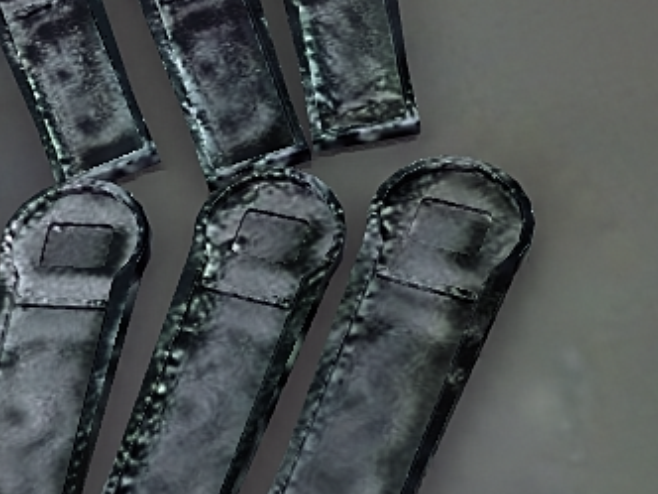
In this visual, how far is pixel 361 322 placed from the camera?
13.4cm

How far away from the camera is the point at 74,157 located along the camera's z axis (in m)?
0.153

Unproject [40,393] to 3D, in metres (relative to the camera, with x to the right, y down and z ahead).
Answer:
(-0.036, 0.018, 0.133)

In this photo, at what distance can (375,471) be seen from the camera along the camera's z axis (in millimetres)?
123

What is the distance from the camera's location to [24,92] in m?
0.159

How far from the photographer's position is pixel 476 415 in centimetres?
12.9

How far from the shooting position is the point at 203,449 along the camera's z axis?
0.127 m

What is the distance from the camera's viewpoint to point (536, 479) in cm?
12.4

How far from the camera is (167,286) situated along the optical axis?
0.143m

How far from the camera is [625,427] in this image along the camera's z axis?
0.414 ft
